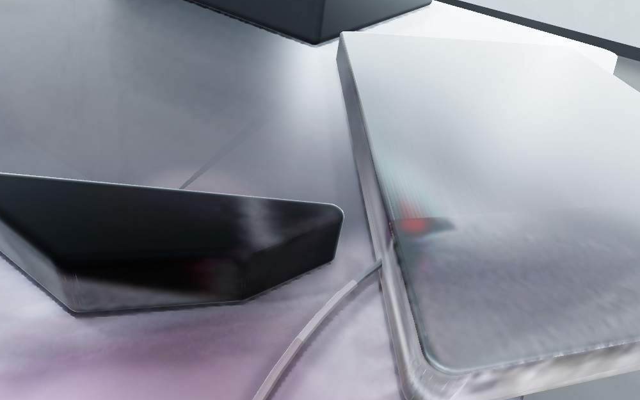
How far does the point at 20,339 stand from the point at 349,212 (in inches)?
5.61

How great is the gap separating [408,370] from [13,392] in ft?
0.394

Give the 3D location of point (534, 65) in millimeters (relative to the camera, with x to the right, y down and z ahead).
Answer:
(185, -116, 376)

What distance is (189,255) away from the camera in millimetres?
146

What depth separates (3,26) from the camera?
0.345 meters

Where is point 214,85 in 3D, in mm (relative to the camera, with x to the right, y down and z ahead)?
(-76, -83, 315)

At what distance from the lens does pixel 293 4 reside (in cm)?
39.9

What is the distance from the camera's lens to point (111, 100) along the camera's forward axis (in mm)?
276

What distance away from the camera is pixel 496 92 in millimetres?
310

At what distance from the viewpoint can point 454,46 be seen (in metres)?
0.386

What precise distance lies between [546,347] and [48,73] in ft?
1.068

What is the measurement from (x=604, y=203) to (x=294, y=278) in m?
0.156

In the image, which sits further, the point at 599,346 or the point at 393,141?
the point at 393,141

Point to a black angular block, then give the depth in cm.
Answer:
[168,244], 14.8 cm

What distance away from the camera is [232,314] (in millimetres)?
163

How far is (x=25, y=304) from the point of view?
15.4 cm

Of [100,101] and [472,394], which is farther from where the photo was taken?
[100,101]

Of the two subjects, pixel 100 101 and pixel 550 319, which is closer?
pixel 550 319
